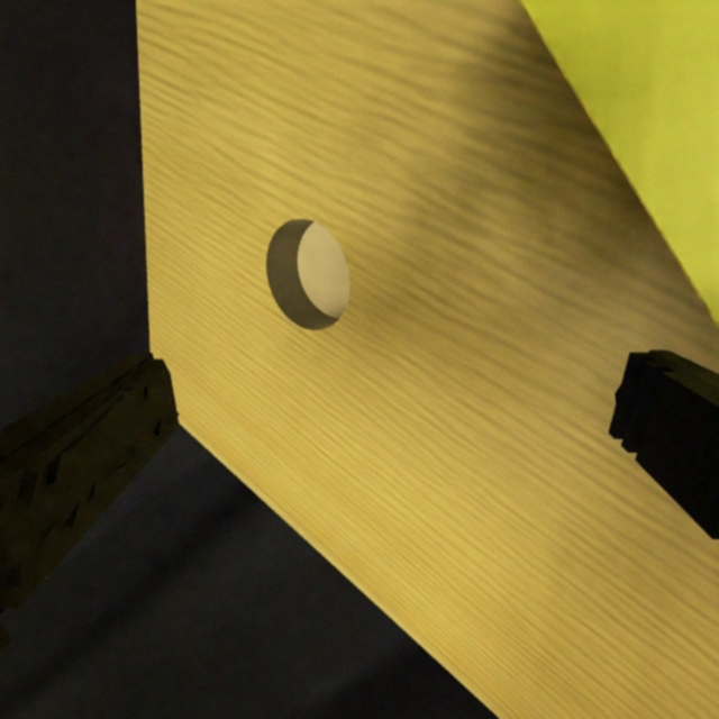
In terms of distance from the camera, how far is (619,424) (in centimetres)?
6.7

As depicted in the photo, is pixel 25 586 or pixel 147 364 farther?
pixel 147 364

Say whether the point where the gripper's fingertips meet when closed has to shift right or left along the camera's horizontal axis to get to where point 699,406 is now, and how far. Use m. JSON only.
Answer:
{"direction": "right", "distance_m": 0.039}

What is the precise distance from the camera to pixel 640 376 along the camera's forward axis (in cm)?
6.2

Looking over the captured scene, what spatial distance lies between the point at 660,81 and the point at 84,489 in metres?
0.093

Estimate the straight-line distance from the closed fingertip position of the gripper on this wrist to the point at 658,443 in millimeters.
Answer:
42

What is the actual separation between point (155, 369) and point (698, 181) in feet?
0.284

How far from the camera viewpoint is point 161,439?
0.068 m

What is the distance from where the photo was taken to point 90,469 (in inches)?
2.04

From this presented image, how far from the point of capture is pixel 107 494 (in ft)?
0.180

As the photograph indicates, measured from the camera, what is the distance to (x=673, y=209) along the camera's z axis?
53 millimetres

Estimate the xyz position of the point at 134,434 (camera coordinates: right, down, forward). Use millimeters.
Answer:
(-36, 12, 61)

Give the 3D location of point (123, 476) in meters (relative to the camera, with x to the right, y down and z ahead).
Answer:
(-0.036, 0.018, 0.058)

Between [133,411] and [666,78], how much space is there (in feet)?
0.290

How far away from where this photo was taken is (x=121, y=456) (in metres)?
0.058

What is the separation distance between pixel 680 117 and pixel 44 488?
9.2 centimetres

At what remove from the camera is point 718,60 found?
0.047 metres

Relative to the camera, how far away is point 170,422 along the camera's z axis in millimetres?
70

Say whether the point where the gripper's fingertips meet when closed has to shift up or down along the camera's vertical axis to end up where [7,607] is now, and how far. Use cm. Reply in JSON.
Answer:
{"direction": "down", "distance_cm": 2.0}

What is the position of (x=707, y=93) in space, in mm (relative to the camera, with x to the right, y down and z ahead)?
(44, -33, 48)

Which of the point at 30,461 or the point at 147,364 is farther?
the point at 147,364

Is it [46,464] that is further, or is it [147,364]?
[147,364]

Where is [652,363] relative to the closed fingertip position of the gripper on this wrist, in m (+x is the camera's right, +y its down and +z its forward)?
(0.040, -0.006, -0.010)
